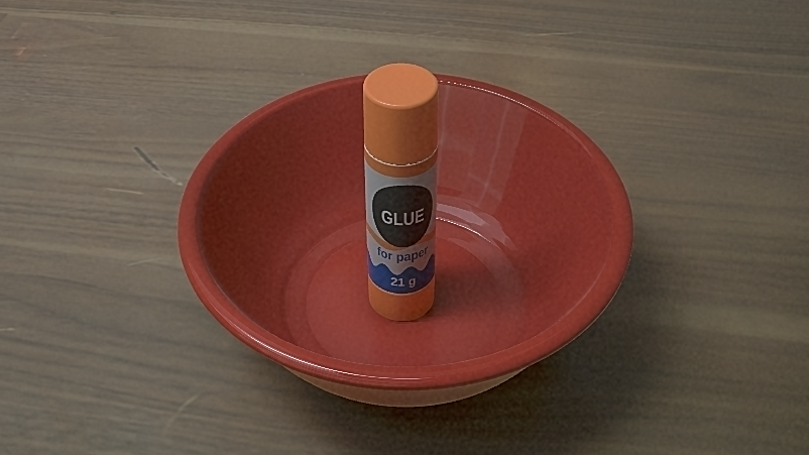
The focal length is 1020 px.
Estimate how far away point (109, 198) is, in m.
0.457
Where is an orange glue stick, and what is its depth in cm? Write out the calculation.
Pixel: (394, 206)
Endpoints: (367, 232), (435, 232)
Size in the image = 435 − 367 = 68 px
True size ≈ 2.5 cm
Depth = focal length × true size ÷ size in the image = 1020 × 2.5 ÷ 68 = 37.5 cm
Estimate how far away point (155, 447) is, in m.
0.352
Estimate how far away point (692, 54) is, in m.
0.533
